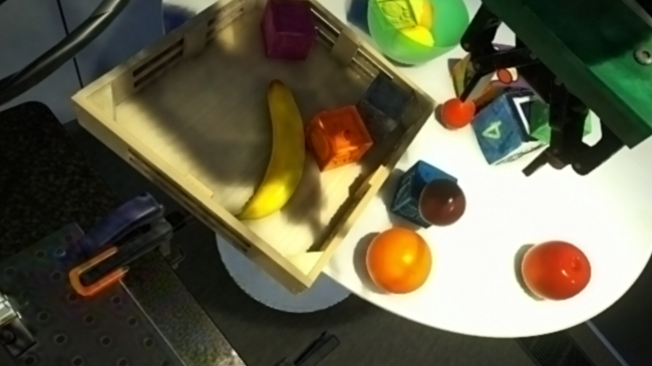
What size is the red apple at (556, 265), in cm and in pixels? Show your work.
Actual span: about 7.4 cm
Endpoints: (556, 239), (556, 300)
Span in the image = 300 - 239 = 61 px
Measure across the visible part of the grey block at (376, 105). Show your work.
Actual span: about 5.4 cm
Endpoints: (363, 96), (399, 121)
Span in the image = sqrt((399 - 363)^2 + (121 - 96)^2) = 44 px
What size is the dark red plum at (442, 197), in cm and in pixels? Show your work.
Actual span: about 5.3 cm
Endpoints: (442, 177), (442, 226)
Span in the image = 226 - 177 = 49 px
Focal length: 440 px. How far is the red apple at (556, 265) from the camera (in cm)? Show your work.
Depth = focal length * actual span / span in the image = 440 * 7.4 / 61 = 53.4 cm
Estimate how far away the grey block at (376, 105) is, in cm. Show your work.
Depth = focal length * actual span / span in the image = 440 * 5.4 / 44 = 54.0 cm
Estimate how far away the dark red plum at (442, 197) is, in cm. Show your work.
Depth = focal length * actual span / span in the image = 440 * 5.3 / 49 = 47.6 cm
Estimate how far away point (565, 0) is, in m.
0.197
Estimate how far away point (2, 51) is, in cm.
105.4
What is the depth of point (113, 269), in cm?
41.1
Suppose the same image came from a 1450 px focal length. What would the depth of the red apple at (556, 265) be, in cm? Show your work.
Depth = focal length * actual span / span in the image = 1450 * 7.4 / 61 = 175.9 cm
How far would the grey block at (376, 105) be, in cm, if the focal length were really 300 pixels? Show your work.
Depth = focal length * actual span / span in the image = 300 * 5.4 / 44 = 36.8 cm
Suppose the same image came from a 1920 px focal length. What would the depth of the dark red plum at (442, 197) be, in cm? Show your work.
Depth = focal length * actual span / span in the image = 1920 * 5.3 / 49 = 207.7 cm
